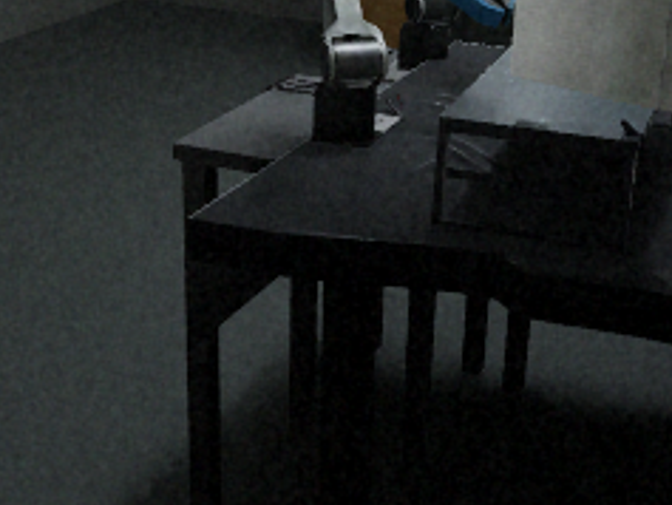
Is the point at x=202, y=154 nearer to the point the photo was taken from than the low platform @ x=525, y=112?
Answer: nope
Looking at this photo, what's the depth of the point at x=202, y=492? Answer in a sentence.
Answer: Measured from the camera, the point at x=202, y=492 is 2.22m away.
So how far away from us is the point at x=545, y=409 in this picture? Answer in a sentence.
Answer: The distance between the lens and the point at x=545, y=409 is 2.68m.
Need depth of the point at x=401, y=66 from the camera. Answer in a sentence.
Answer: In camera coordinates, the point at x=401, y=66 has a depth of 2.48m.
